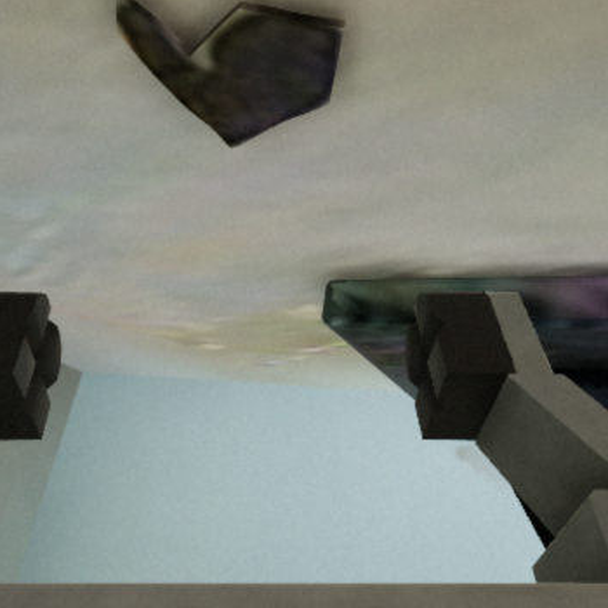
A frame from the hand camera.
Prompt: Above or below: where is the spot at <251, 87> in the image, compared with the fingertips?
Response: Above

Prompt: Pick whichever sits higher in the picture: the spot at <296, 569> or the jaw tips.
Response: The jaw tips

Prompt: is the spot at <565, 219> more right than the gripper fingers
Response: Yes

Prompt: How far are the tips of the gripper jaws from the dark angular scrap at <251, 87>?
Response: Approx. 6.5cm

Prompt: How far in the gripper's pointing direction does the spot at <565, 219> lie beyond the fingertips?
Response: Approx. 6.6cm

